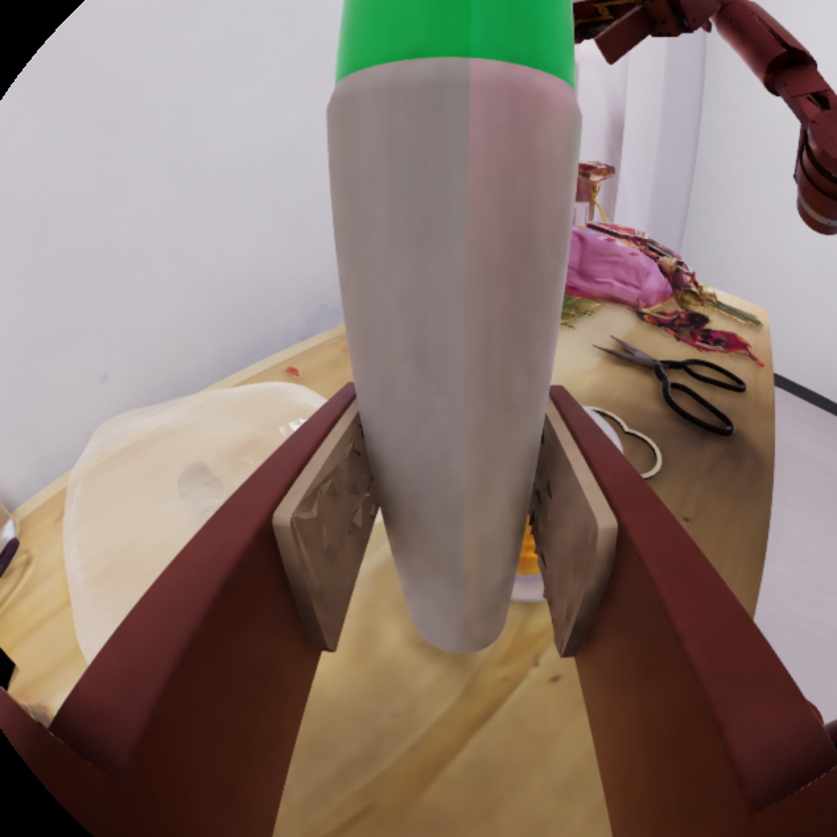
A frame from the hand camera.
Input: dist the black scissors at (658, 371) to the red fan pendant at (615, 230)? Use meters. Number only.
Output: 0.257
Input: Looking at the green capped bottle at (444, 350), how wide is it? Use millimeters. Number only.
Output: 23
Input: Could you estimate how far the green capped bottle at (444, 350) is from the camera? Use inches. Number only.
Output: 1.4
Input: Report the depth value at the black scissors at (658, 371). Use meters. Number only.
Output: 0.303
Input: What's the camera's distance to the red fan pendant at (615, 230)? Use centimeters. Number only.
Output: 45.3
